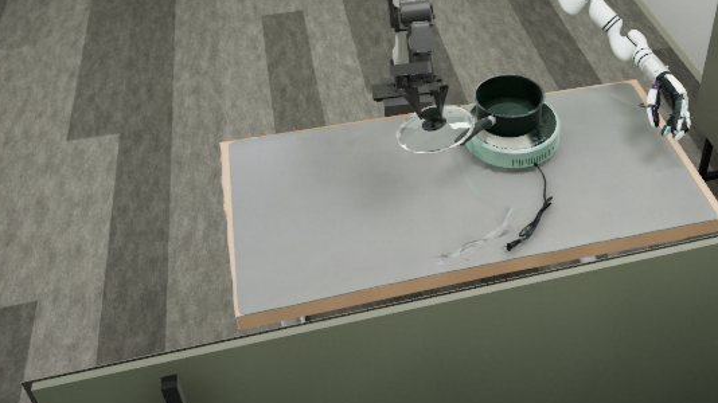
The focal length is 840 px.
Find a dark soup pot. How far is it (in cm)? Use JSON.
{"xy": [508, 97], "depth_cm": 236.5}
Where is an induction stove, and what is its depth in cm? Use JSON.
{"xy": [543, 140], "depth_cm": 222.7}
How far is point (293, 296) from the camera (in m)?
1.906
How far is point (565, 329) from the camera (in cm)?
157.1
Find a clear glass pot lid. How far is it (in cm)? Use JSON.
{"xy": [443, 139], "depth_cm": 197.5}
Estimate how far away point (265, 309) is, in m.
1.876
